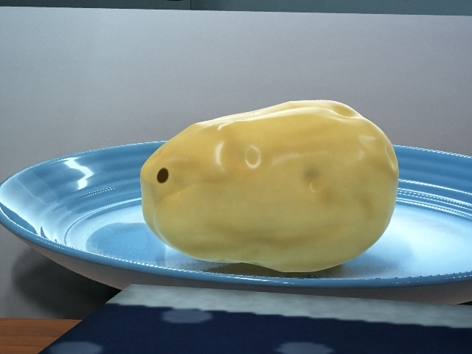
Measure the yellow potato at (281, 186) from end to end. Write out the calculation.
Physical span: about 8.4 cm
Opposite edges: (141, 186), (398, 186)
Span in pixels = 398 - 141 = 257 px
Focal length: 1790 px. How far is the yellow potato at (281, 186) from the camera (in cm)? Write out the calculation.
Distance from the camera = focal length * physical span / span in pixels = 1790 * 8.4 / 257 = 58.5 cm
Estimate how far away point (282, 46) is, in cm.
111.9
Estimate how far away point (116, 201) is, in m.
0.641
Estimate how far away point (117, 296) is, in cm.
31.4
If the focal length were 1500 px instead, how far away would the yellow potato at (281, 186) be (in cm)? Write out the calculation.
Distance from the camera = focal length * physical span / span in pixels = 1500 * 8.4 / 257 = 49.0 cm
